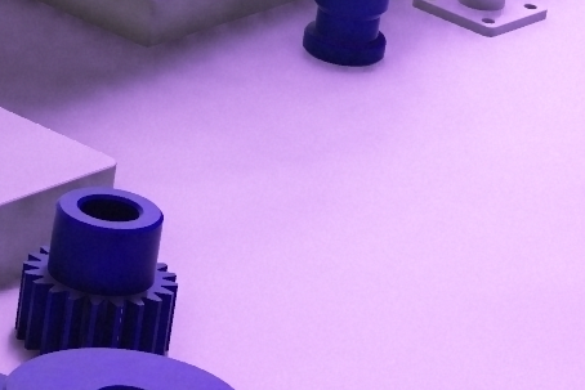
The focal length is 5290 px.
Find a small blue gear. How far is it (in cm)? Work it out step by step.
Pixel: (116, 303)
Endpoints: (22, 270), (168, 271)
Apparent span = sqrt((168 - 22)^2 + (271 - 270)^2) = 146 px
Physical span: about 2.2 cm
Distance from the camera = focal length * physical span / apparent span = 5290 * 2.2 / 146 = 79.7 cm
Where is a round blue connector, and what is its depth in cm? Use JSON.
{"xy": [351, 22], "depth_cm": 87.3}
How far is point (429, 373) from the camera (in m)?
0.77
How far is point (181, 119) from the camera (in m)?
0.84
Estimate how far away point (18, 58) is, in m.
0.85
